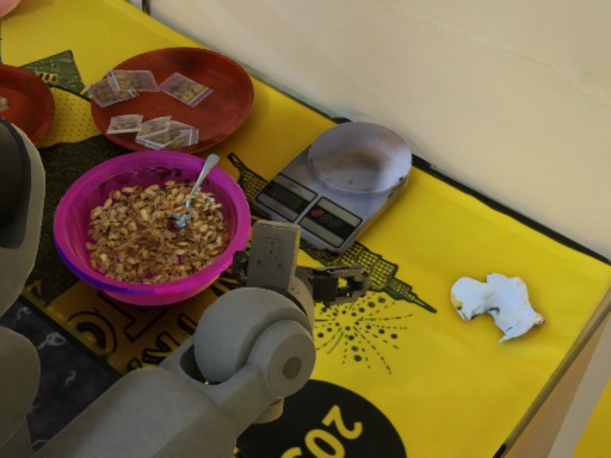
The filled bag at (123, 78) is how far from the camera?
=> 136.5 cm
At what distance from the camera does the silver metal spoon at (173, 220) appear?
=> 114.1 cm
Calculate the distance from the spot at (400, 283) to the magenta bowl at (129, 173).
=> 39.7 cm
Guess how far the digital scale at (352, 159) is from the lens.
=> 124.0 cm
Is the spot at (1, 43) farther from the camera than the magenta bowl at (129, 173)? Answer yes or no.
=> yes
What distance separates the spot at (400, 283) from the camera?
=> 112.9 cm
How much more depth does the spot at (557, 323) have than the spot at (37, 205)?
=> 47.8 cm
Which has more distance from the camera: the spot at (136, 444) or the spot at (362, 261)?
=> the spot at (362, 261)
